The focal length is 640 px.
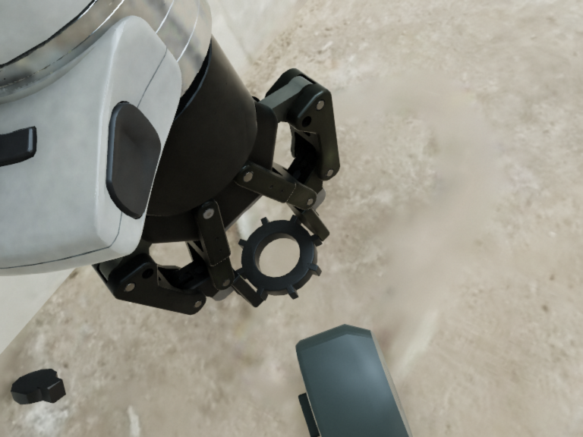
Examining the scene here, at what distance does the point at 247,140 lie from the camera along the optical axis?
0.257 metres

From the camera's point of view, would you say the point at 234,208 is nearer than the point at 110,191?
No

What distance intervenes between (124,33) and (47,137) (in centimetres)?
3.7

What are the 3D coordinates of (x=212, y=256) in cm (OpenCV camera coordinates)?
(-3.9, 1.8, 30.9)

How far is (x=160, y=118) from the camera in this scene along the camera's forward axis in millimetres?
197

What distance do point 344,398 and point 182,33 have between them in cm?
25.1

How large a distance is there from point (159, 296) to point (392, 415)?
161mm

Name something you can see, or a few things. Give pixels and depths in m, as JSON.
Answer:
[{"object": "dark grey switch box", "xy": [360, 394], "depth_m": 0.377}, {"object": "black ring nut", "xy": [287, 227], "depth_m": 0.383}]

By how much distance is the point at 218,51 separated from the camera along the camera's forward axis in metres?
0.239

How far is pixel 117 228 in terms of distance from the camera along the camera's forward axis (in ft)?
0.573

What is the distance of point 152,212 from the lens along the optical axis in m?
0.258

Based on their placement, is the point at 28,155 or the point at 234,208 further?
the point at 234,208

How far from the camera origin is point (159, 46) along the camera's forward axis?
0.192m

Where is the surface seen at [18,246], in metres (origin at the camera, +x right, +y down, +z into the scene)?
(-0.076, 0.008, 0.176)

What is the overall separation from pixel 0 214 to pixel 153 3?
0.076 metres

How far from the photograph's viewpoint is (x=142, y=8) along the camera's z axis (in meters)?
0.186

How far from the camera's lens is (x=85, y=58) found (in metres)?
0.179

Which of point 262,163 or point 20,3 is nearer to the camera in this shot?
point 20,3
